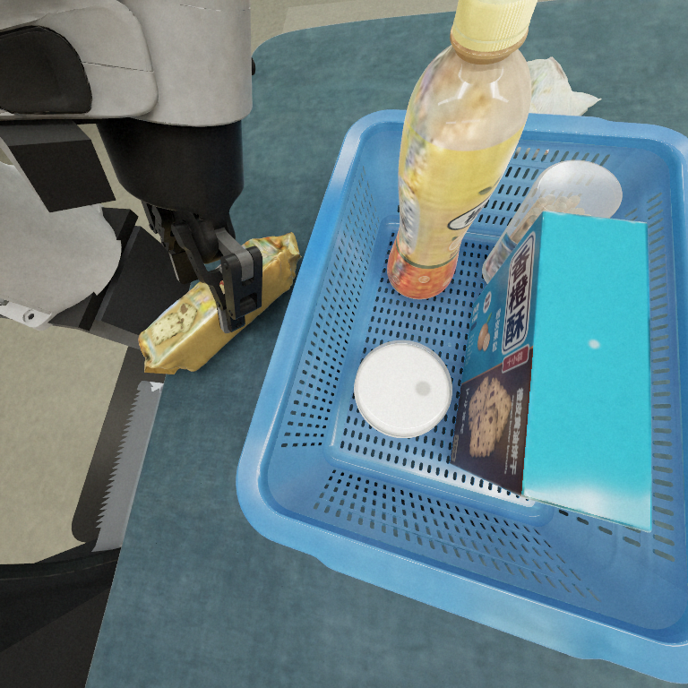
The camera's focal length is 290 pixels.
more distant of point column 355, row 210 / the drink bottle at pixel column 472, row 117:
point column 355, row 210
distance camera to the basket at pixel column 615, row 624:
14.3 cm
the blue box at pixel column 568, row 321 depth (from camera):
15.0 cm
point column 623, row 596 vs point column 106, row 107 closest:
point column 106, row 107
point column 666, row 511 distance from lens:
23.6 cm
